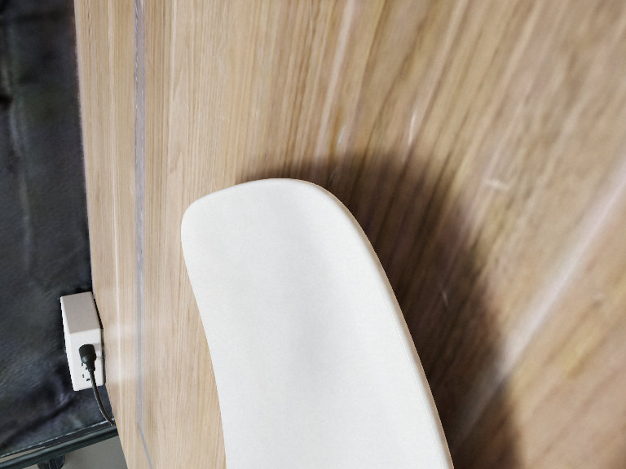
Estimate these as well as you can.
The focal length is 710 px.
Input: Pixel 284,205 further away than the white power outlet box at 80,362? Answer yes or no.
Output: no
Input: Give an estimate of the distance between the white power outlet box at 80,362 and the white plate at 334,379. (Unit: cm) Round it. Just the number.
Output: 83
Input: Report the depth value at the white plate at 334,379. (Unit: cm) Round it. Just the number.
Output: 26
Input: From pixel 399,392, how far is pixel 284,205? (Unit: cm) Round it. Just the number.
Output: 8
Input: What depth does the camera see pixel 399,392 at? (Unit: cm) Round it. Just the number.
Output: 20
